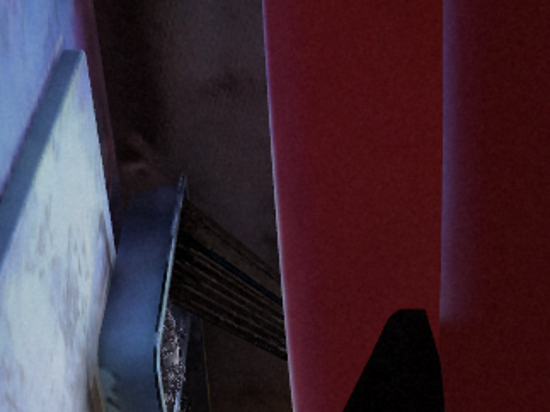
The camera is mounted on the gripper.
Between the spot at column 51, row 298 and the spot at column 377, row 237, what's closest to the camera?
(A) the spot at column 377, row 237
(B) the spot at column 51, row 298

(A) the spot at column 377, row 237

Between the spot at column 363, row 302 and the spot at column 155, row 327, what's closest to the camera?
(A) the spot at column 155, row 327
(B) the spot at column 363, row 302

(B) the spot at column 363, row 302

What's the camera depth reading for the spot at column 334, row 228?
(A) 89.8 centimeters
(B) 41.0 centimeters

(B) 41.0 centimeters

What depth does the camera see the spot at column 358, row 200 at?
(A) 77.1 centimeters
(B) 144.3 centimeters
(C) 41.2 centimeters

(C) 41.2 centimeters

